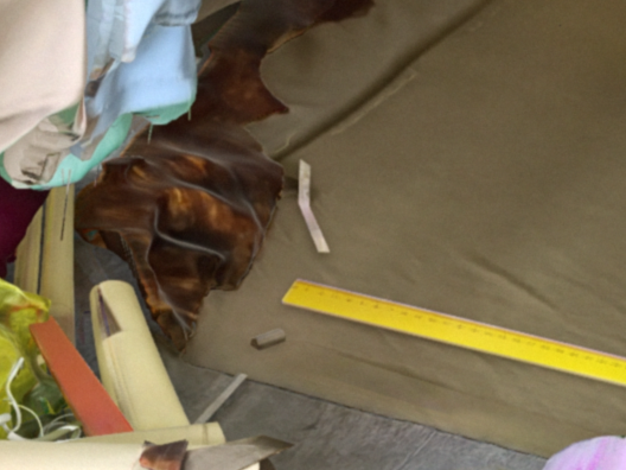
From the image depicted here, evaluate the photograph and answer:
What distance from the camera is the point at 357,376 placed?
246.0cm

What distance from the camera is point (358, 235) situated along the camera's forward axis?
2627 millimetres

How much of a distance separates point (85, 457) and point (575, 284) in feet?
1.721

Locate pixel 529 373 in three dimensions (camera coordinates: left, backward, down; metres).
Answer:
(-0.147, -2.483, 0.094)

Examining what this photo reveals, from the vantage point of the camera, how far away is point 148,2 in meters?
2.304

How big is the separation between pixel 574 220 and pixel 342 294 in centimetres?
22.3

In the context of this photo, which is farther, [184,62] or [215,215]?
[215,215]

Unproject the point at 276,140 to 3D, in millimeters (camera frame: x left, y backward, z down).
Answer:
(27, -2741, -71)

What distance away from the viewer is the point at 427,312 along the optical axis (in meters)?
2.533

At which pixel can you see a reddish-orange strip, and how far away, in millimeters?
(68, 362), 2359 millimeters

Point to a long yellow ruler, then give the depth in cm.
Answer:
(569,360), 249.4 cm

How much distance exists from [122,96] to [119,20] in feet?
0.362

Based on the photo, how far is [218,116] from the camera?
2.757m

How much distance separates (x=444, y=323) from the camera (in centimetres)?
252.2

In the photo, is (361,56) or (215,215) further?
(361,56)

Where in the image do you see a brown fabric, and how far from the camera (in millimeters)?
(155, 207), 2583 millimeters

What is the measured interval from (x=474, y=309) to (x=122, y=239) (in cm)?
25.1

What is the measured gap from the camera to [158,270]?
8.341ft

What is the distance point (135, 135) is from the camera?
270.5 centimetres

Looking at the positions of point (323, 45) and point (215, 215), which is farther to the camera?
point (323, 45)
